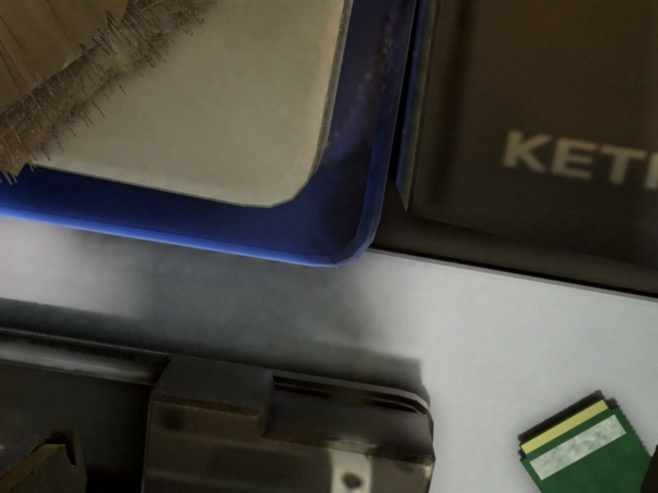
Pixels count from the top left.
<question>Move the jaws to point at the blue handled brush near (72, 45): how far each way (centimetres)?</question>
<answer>left: 4.1 centimetres; up: 4.7 centimetres</answer>
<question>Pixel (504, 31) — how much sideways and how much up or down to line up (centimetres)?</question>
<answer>right: 2.6 centimetres; up: 4.1 centimetres</answer>
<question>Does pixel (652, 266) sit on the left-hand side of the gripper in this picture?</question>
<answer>no</answer>
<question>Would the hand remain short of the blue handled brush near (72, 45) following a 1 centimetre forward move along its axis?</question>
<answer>yes</answer>
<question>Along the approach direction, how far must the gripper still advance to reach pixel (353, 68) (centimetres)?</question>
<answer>about 8.1 centimetres</answer>
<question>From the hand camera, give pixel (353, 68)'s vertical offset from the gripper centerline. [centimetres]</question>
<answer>up: 3.2 centimetres</answer>
